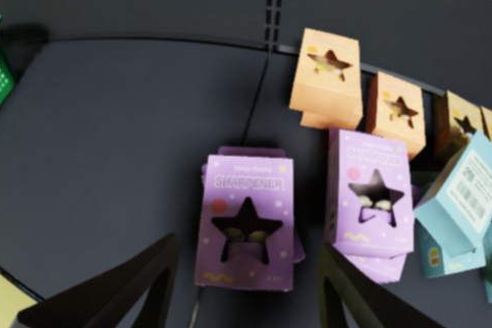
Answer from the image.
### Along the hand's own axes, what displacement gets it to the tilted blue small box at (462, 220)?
Measured from the fingertips in gripper coordinates, the tilted blue small box at (462, 220) lies 0.144 m to the right, 0.011 m down and 0.032 m forward.

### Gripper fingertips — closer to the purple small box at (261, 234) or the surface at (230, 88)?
My pick is the purple small box at (261, 234).

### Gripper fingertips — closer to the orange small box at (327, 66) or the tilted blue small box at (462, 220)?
My pick is the tilted blue small box.

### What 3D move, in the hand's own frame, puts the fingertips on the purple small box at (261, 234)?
It's 0.005 m to the right, 0.014 m down and 0.026 m forward.

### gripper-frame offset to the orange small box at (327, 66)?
In the end effector's frame, the offset from the fingertips to the orange small box at (327, 66) is 0.067 m to the right, 0.061 m up and 0.179 m forward.

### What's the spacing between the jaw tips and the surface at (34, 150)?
It measures 0.281 m.

